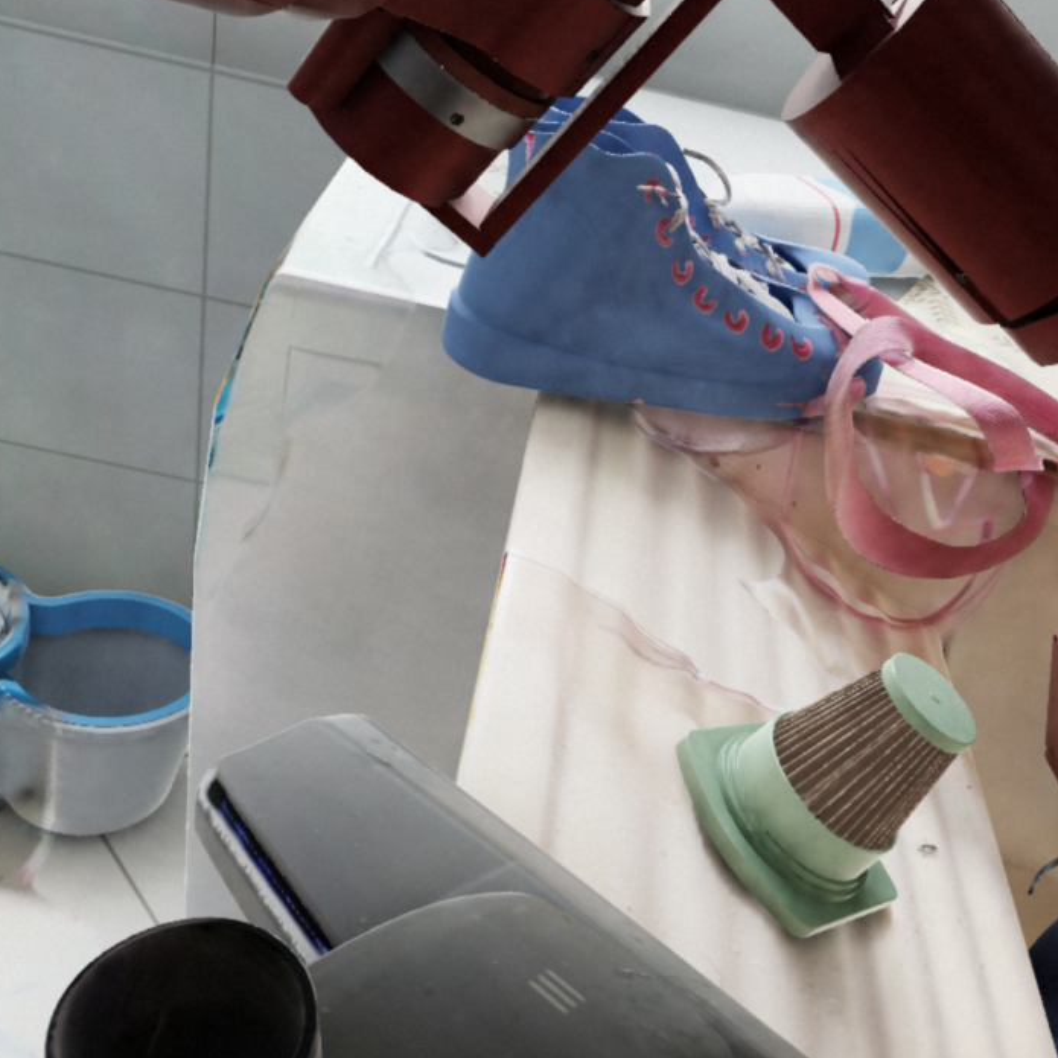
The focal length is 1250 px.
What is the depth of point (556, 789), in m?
0.421
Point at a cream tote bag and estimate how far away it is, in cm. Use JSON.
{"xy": [929, 361], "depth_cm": 66.8}
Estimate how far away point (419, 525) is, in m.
0.803
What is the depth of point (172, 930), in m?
0.184
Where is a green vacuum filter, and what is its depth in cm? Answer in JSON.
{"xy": [850, 766], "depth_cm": 43.8}
